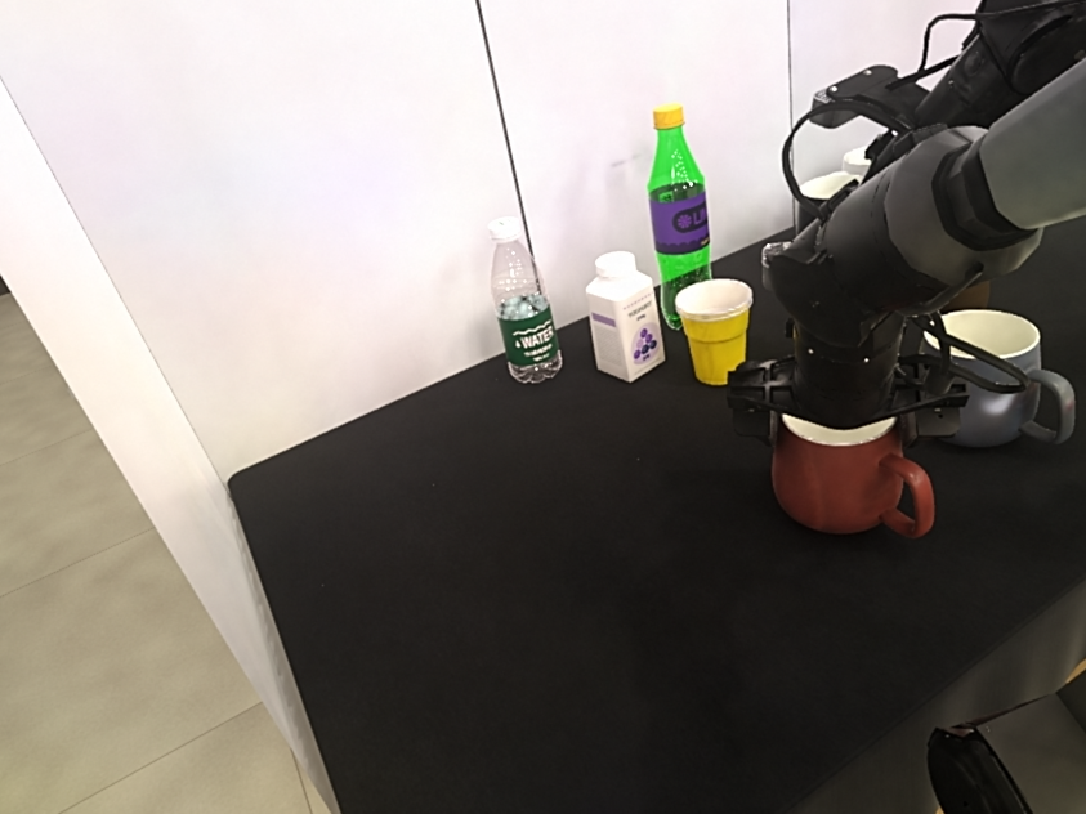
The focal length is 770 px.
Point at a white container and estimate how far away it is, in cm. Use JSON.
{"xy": [620, 311], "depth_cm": 77.9}
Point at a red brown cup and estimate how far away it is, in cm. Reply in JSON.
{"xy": [871, 461], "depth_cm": 53.1}
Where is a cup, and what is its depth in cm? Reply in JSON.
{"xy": [720, 294], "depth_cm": 78.8}
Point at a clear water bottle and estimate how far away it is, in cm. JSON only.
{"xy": [537, 334], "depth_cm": 82.3}
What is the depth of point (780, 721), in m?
0.463
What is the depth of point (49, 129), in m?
0.631
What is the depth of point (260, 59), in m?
0.685
